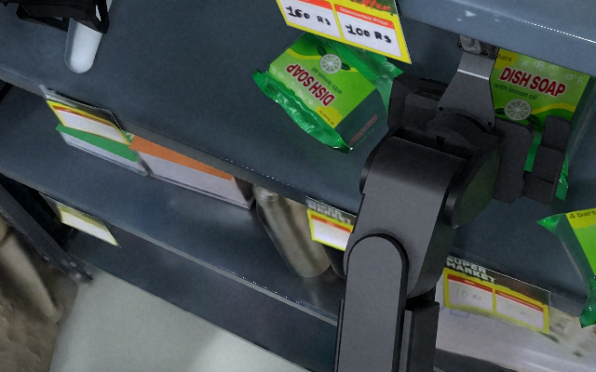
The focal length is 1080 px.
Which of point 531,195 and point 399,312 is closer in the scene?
point 399,312

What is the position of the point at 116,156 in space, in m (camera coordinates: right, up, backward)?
(-0.255, 0.041, -1.514)

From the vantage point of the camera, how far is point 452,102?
817mm

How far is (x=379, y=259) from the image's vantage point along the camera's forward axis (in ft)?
2.422

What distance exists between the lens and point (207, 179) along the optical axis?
142.5 centimetres

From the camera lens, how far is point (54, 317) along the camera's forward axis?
6.407ft

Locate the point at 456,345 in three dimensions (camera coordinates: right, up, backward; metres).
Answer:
(0.183, -0.184, -1.241)

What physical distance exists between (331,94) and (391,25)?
0.329 meters

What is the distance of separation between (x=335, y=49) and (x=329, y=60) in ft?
0.043

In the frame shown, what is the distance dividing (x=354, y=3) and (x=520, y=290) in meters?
0.382

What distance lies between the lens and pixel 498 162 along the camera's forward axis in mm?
796

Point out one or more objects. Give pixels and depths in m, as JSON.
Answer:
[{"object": "price card", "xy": [476, 287], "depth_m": 0.990}]

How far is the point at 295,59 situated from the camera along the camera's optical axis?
1.038 m

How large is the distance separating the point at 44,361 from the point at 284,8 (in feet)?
4.339

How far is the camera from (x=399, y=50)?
0.701 meters

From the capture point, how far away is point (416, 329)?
747 millimetres

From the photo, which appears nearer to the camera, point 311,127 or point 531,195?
point 531,195

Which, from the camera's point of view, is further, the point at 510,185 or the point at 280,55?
the point at 280,55
